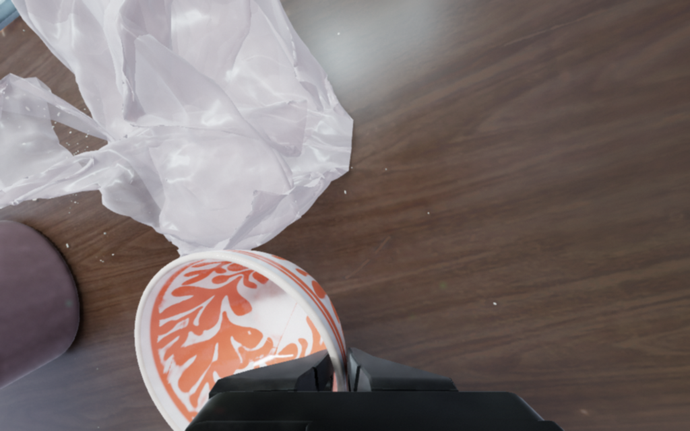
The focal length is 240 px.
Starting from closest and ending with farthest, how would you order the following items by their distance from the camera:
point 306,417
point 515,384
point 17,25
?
point 306,417 < point 515,384 < point 17,25

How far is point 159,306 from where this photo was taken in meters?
0.13

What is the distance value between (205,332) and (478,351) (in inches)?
8.33

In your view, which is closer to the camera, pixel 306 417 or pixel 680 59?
pixel 306 417

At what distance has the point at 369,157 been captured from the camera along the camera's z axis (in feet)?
0.66

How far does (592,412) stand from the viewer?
19.2 cm

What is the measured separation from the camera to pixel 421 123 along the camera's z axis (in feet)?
0.62

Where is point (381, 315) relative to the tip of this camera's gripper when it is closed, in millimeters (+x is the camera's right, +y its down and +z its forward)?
(35, 15, 94)

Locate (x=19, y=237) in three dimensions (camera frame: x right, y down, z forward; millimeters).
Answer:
(-370, 25, 275)

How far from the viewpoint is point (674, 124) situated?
0.16 meters

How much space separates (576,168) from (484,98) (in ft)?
0.27

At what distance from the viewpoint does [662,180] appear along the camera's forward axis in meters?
0.16

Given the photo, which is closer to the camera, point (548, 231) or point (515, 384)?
point (548, 231)

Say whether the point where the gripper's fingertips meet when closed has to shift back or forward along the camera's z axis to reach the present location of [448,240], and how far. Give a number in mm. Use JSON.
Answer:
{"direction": "forward", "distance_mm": 73}

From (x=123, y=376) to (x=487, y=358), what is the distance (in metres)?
0.42

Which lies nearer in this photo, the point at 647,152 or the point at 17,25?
the point at 647,152

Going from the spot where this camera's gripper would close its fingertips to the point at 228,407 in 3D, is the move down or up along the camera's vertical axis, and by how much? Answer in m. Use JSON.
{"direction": "up", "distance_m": 0.038}

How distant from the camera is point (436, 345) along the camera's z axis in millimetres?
212

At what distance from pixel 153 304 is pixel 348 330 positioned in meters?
0.16

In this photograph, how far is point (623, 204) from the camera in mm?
170

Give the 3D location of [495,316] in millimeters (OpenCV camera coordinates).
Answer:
(123, 83, 198)

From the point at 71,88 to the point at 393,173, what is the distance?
353mm

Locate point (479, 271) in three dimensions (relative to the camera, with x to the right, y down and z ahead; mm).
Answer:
(109, 45, 196)

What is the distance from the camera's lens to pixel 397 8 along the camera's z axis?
0.18 m

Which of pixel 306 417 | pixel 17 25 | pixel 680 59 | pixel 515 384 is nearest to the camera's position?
pixel 306 417

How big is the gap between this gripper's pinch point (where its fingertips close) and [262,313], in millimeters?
68

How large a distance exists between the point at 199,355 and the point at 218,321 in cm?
2.0
